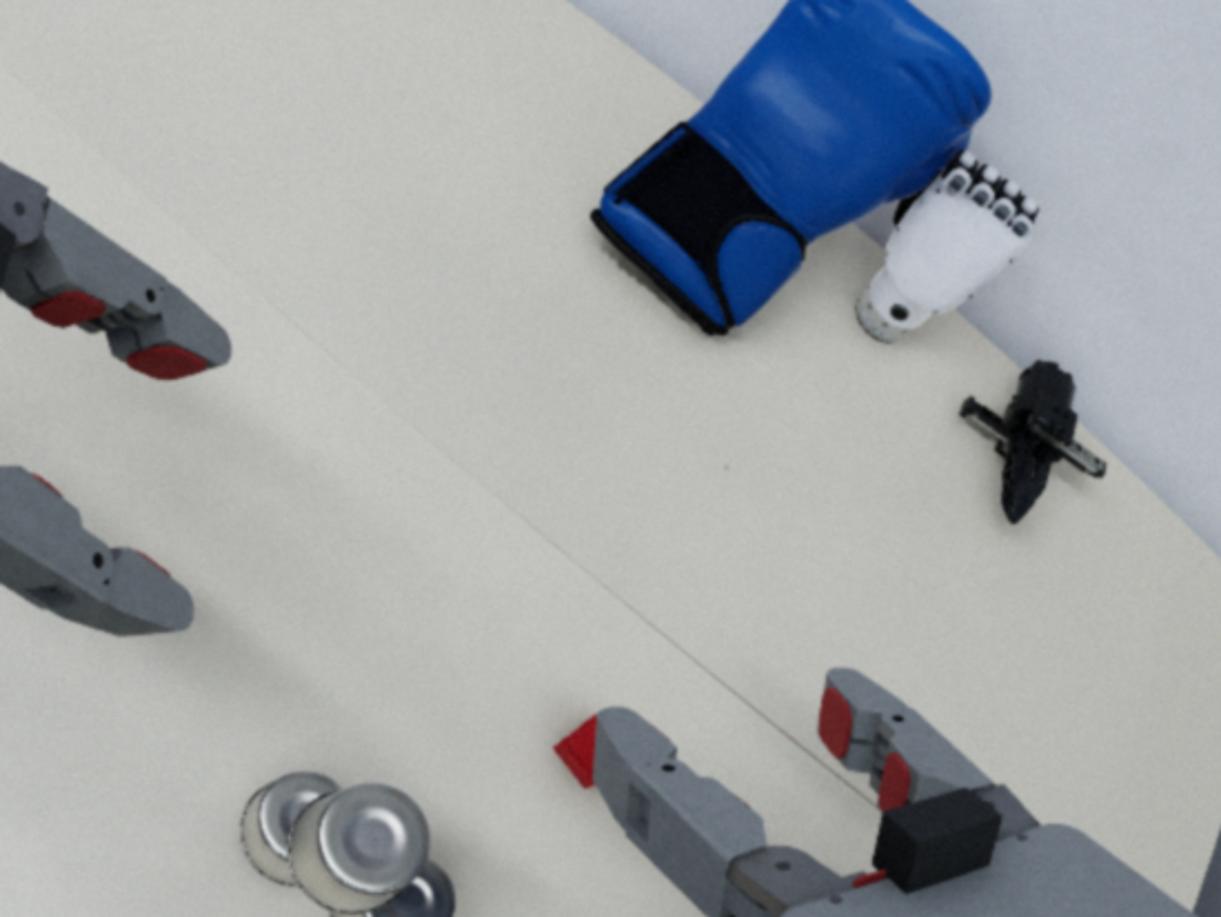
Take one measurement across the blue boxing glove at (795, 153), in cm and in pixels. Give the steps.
Actual size ≈ 13.5 cm
Edge pixels: (721, 81), (862, 217)
Size in pixels = √((862 - 721)² + (217 - 81)²) = 196 px
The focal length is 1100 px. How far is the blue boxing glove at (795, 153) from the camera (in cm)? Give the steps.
Distance = focal length × actual size / size in pixels = 1100 × 13.5 / 196 = 75.8 cm
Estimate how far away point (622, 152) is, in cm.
84.7
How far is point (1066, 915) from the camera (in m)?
0.328
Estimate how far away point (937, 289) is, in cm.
76.4
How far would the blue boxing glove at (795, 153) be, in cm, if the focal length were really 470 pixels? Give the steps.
Distance = focal length × actual size / size in pixels = 470 × 13.5 / 196 = 32.4 cm
